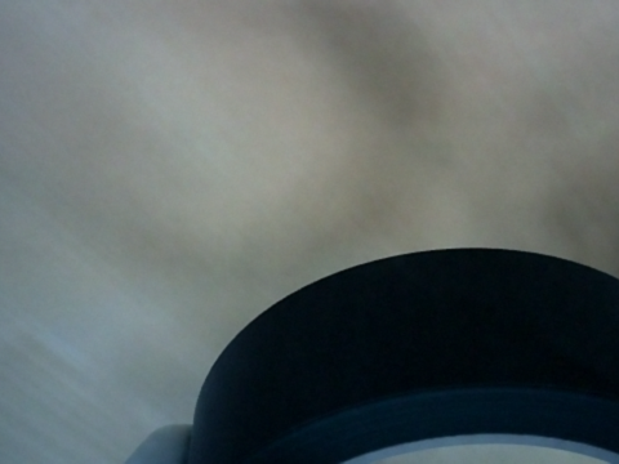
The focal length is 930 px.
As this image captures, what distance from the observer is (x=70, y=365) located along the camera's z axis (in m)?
0.19

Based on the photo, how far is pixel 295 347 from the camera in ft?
0.30

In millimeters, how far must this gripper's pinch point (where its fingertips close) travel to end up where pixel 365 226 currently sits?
56

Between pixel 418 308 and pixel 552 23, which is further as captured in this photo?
pixel 552 23

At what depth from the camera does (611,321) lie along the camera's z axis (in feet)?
0.30

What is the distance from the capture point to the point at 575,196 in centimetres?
16.1

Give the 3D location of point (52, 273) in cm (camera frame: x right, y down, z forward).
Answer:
(-4.8, 0.8, 17.4)

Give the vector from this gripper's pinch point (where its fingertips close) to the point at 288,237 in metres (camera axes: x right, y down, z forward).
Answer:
(-0.006, -0.024, 0.051)

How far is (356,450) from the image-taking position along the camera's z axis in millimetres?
86

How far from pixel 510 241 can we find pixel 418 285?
8.0 centimetres

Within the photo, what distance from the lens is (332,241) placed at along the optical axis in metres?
0.17

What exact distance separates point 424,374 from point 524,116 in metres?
0.08

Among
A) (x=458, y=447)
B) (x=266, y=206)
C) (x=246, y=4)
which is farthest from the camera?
(x=458, y=447)

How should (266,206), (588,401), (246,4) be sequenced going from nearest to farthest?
(588,401) → (246,4) → (266,206)

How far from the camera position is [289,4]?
139 millimetres

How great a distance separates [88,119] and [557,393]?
97 mm

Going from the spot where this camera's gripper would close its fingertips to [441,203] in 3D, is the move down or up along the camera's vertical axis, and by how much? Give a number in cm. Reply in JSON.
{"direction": "up", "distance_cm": 3.0}

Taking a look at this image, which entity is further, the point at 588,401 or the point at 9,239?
the point at 9,239

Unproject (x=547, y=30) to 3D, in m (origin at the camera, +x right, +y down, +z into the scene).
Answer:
(0.036, -0.030, 0.141)

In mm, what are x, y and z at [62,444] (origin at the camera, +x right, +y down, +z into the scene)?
(-54, 47, 206)

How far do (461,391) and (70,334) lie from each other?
0.393ft

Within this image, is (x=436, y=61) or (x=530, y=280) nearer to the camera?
(x=530, y=280)

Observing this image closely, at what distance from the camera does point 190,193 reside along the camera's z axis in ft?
0.53

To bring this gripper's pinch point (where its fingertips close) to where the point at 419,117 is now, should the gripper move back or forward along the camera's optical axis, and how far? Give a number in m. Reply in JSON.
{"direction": "forward", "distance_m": 0.035}

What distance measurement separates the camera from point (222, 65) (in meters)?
0.15

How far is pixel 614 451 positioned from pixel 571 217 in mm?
83

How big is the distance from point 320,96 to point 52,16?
43mm
